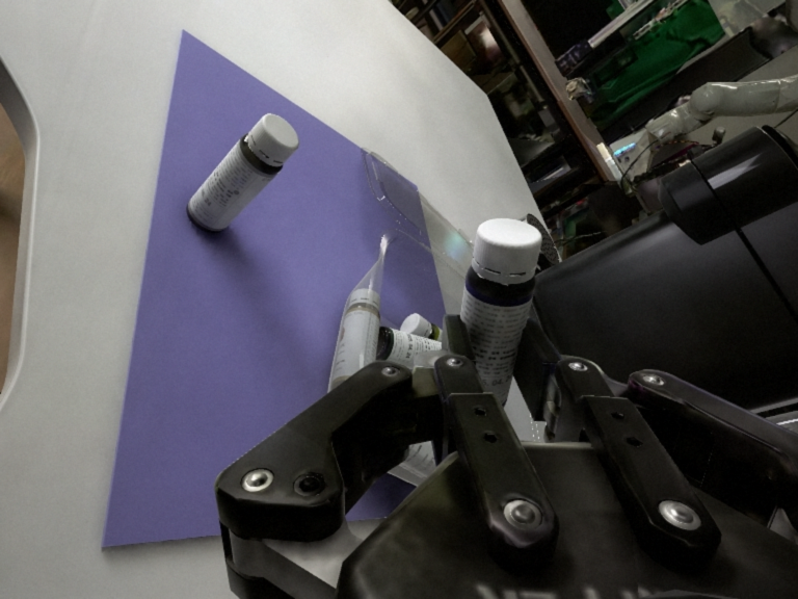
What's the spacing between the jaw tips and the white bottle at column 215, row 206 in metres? 0.160
